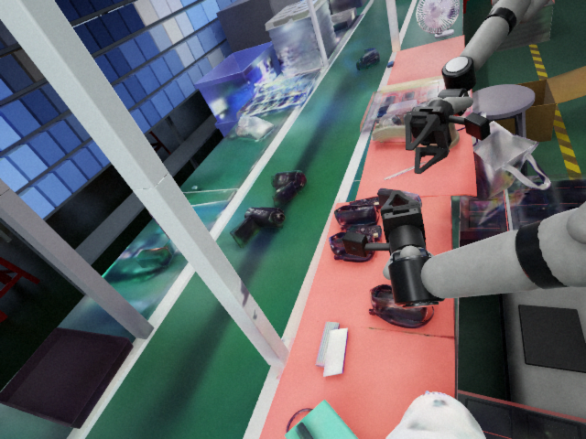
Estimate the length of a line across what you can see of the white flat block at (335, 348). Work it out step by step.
Real span ≈ 9.0 cm
Edge pixels: (333, 374), (338, 328)
Apparent span = √((338 − 333)² + (374 − 328)²) = 46 px
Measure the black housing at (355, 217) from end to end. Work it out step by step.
Real span ≈ 11.1 cm
Edge pixels: (335, 217), (378, 217)
Apparent span = 378 − 335 = 43 px
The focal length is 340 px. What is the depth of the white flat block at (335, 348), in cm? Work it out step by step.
Distance = focal length × real span ÷ apparent span = 340 × 9.0 ÷ 46 = 66.5 cm
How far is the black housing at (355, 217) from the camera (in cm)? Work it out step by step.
Distance = focal length × real span ÷ apparent span = 340 × 11.1 ÷ 43 = 87.8 cm
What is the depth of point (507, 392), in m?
1.025
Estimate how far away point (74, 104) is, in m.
0.346
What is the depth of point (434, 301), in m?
0.429
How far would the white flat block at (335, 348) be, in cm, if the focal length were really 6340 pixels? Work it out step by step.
Distance = focal length × real span ÷ apparent span = 6340 × 9.0 ÷ 46 = 1240.4 cm
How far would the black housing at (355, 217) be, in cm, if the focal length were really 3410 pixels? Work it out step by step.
Distance = focal length × real span ÷ apparent span = 3410 × 11.1 ÷ 43 = 880.3 cm
